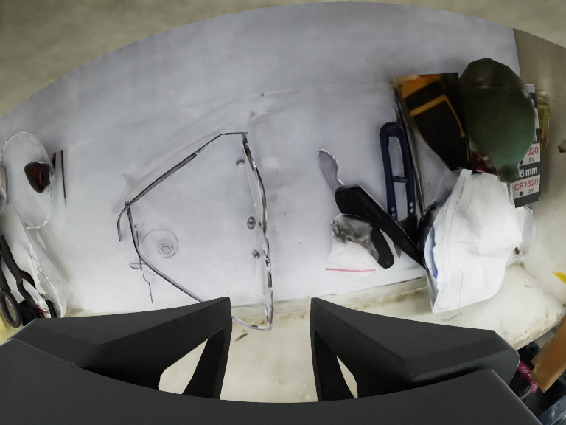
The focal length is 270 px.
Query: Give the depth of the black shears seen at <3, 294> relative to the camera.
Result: Depth: 16.2cm.
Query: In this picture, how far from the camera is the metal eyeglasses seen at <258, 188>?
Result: It's about 13.4cm away.
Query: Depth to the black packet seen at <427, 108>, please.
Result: Roughly 12.9cm.
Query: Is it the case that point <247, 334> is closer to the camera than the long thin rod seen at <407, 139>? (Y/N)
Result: N.
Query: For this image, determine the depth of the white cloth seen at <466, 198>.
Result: It's roughly 14.3cm from the lens.
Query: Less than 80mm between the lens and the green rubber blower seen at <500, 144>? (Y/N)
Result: N.
